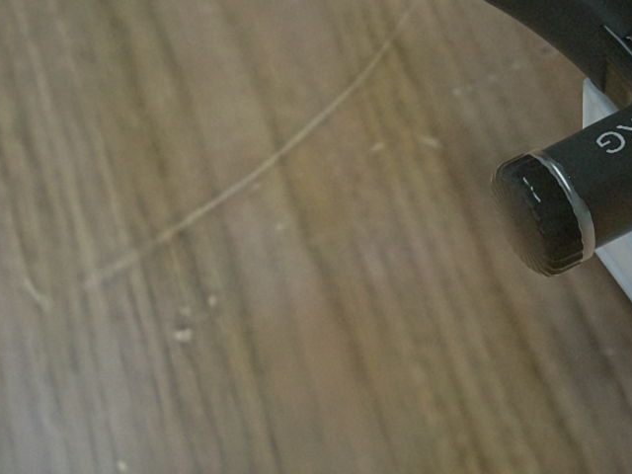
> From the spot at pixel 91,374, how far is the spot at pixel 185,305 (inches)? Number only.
1.0
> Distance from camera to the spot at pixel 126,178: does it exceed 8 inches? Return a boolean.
True
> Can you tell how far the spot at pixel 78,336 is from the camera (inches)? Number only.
17.4
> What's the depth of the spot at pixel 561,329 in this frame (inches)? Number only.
17.0
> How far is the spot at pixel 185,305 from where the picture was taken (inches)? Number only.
17.5
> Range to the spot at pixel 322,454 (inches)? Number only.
16.5
